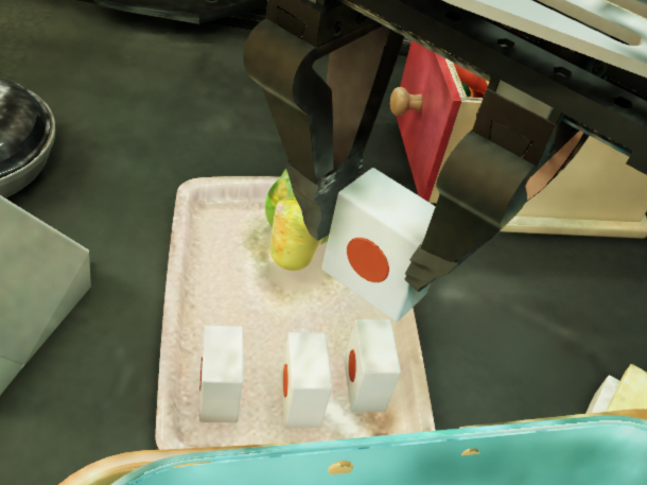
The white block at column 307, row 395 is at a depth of 374 millimetres.
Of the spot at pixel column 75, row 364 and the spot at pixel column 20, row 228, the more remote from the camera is the spot at pixel column 75, row 364.
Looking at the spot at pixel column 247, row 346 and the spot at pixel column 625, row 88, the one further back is the spot at pixel column 247, row 346.
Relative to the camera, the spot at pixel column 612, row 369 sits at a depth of 461 millimetres.
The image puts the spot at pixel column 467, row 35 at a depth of 174 millimetres.
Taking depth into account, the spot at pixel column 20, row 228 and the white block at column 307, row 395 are 161 millimetres apart.
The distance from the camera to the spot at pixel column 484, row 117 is 181 millimetres.
